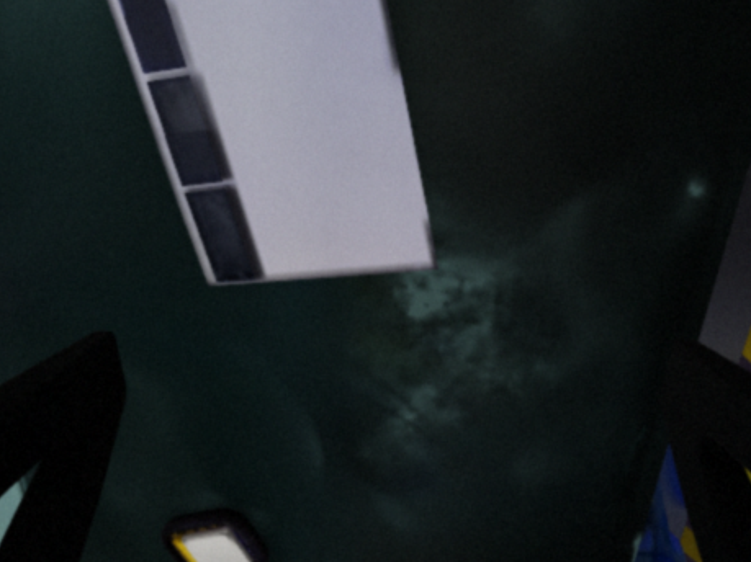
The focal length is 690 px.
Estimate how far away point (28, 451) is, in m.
0.086
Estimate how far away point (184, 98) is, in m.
0.242
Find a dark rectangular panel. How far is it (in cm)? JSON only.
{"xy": [172, 115], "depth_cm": 24.5}
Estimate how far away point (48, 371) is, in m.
0.093
